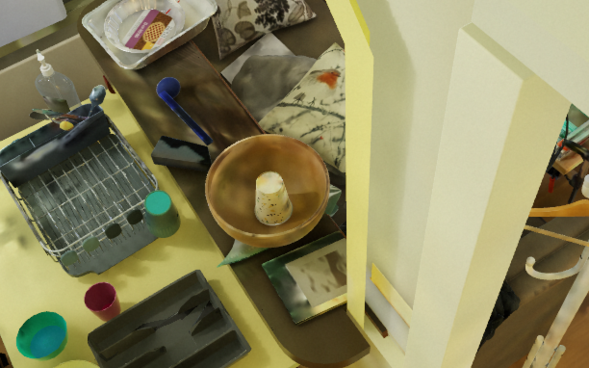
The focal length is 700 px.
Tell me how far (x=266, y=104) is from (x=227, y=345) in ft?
3.848

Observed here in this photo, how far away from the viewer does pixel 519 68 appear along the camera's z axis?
60.2cm

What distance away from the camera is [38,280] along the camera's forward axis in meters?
1.776

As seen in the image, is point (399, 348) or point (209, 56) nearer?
point (399, 348)

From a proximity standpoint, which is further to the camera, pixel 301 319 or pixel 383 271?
pixel 301 319

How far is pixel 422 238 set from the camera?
1.072m

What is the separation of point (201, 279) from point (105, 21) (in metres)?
0.814

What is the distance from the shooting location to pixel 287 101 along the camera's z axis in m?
2.473

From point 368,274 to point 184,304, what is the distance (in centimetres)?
50.5

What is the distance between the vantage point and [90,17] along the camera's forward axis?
200.6 cm

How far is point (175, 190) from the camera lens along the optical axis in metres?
1.909

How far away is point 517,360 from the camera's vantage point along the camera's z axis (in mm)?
2434

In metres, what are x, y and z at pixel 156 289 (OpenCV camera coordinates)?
(-0.343, 0.262, 1.739)

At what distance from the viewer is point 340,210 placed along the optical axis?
2355 mm

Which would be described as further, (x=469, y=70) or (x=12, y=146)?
(x=12, y=146)

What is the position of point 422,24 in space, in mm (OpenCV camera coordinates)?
(143, -177, 781)

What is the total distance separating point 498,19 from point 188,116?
4.118 feet
